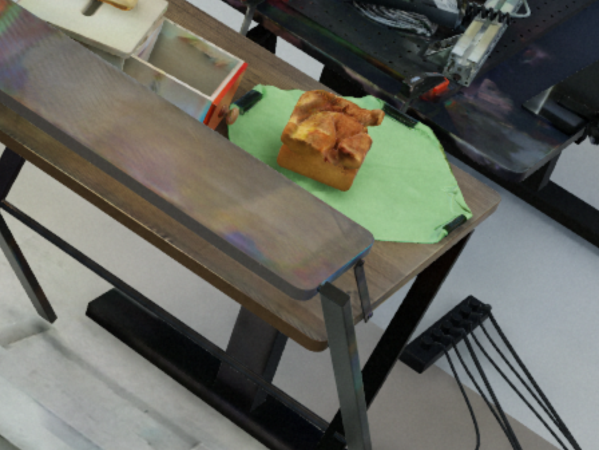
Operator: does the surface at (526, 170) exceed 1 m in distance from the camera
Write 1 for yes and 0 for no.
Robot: 1
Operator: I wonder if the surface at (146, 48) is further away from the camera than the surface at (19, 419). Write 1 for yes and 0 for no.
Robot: 0
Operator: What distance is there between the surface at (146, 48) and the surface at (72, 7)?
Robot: 0.11 m
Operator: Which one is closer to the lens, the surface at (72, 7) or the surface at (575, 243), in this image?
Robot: the surface at (72, 7)
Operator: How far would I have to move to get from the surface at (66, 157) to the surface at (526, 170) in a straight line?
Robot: 0.62 m
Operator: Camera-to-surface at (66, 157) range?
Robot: 2.15 m
